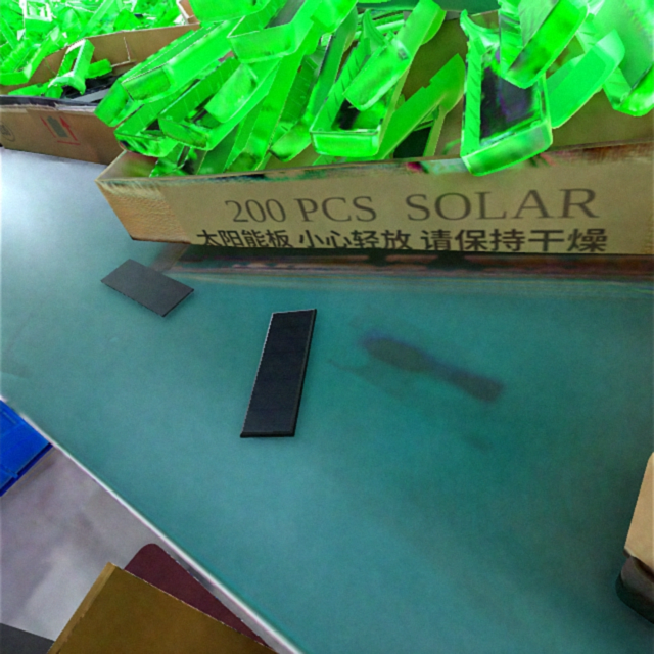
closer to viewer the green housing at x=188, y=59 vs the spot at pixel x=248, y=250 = the green housing at x=188, y=59
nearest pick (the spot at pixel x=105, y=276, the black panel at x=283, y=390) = the black panel at x=283, y=390
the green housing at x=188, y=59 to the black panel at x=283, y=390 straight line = 0.208m
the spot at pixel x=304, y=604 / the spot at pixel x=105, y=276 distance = 0.319m
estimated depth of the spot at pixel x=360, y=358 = 0.280m
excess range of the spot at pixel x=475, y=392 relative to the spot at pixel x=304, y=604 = 0.047m
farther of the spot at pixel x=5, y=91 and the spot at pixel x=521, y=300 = the spot at pixel x=5, y=91
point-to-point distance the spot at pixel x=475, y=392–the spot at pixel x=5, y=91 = 0.790m
